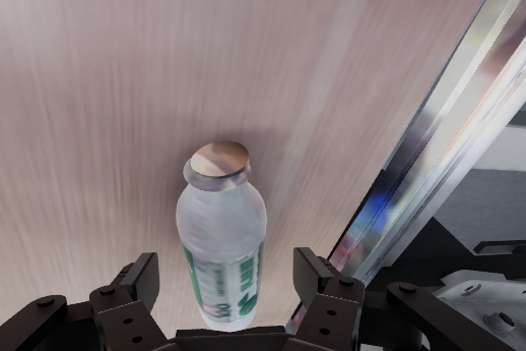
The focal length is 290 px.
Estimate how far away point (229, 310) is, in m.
0.156
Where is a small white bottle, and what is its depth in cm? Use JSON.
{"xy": [234, 258], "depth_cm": 12.5}
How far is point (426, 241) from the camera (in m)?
0.292
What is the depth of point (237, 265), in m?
0.129
